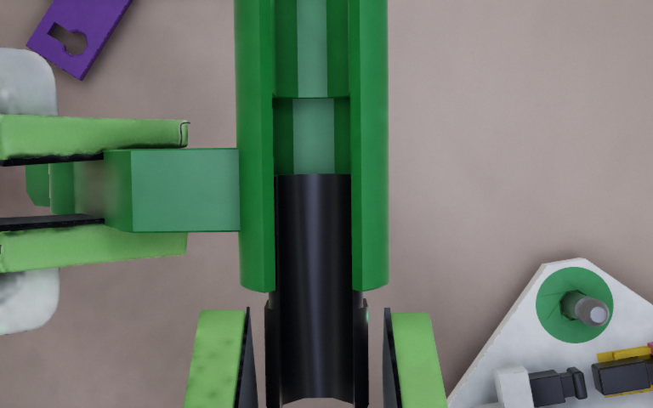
What's the straight distance from the dark grey block near 626,376 over to the lock plate near 91,19?
A. 129.4 centimetres B. 27.4 centimetres C. 59.5 centimetres D. 281.6 centimetres
Answer:
B.
How far is the point at 92,186 from me, looking through this camera?
A. 103.0 centimetres B. 28.4 centimetres C. 14.9 centimetres D. 54.1 centimetres
Answer:
C.
Which of the two, the lock plate near 91,19 or the pivot near 584,303, is further from the camera?
A. the pivot B. the lock plate
Answer:
B.
If I drew a straight line from the point at 15,28 to the pivot near 584,303, how long would it be?
A. 131.8 centimetres B. 27.6 centimetres C. 46.5 centimetres D. 78.2 centimetres
Answer:
B.
Measure the point at 231,137 to the point at 312,166, straight line.
A. 12.7 centimetres B. 21.0 centimetres
Answer:
B.
Distance, the point at 92,186 to the point at 332,59?
A. 3.8 centimetres B. 5.4 centimetres
Answer:
B.
From where this photo was taken, how far away is the point at 312,166?
A. 35.2 centimetres B. 22.2 centimetres C. 13.9 centimetres
Answer:
C.
the camera and the dark grey block near 626,376 less than 16 centimetres apart?
A. Yes B. No
Answer:
B.
